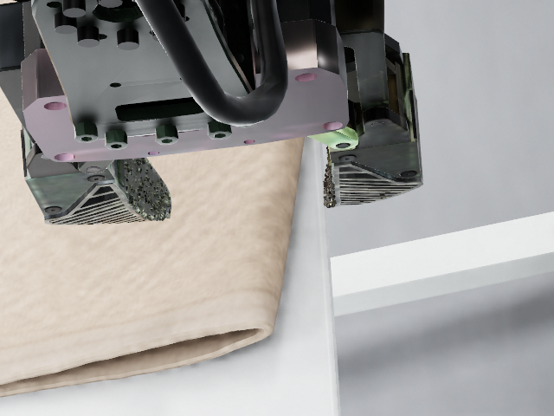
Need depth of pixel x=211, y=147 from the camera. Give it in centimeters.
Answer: 60.1 cm
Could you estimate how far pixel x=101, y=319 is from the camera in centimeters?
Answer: 74.9 cm
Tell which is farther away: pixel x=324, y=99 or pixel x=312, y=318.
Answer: pixel x=312, y=318
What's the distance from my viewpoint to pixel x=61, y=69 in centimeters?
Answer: 49.6 cm
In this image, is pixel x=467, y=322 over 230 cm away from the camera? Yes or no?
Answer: no
